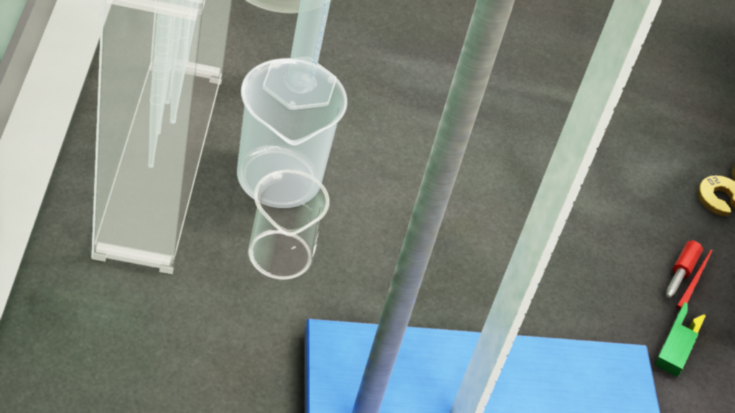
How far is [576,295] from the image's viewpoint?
2.464 ft

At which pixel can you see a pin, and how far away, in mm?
(691, 254), 772 mm

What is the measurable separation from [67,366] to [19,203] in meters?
1.063

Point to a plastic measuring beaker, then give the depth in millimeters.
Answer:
(301, 91), 751 millimeters

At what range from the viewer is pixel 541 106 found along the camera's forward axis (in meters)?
0.848

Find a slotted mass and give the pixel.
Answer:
[703,192]

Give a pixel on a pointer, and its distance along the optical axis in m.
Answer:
[669,355], 0.724 m

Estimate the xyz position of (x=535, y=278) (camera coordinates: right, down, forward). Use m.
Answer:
(0.067, 0.029, 0.548)

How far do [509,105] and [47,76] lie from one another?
44.36 inches

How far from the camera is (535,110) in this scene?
845 mm

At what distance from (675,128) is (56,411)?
1.391ft

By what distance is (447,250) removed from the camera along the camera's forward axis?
0.756m

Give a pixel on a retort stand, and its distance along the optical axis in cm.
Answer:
(463, 370), 68.8 cm

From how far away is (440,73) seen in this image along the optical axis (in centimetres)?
85.1

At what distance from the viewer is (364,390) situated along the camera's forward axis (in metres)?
0.622

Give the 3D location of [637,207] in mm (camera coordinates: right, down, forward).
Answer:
(158, 1, 804)

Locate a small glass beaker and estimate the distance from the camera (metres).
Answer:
(284, 203), 0.725 metres

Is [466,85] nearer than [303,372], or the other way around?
[466,85]

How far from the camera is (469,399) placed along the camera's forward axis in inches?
24.91

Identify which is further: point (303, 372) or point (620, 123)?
point (620, 123)

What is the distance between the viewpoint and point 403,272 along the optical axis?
1.828 feet

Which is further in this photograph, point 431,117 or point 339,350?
point 431,117

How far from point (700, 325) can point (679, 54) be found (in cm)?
23.4
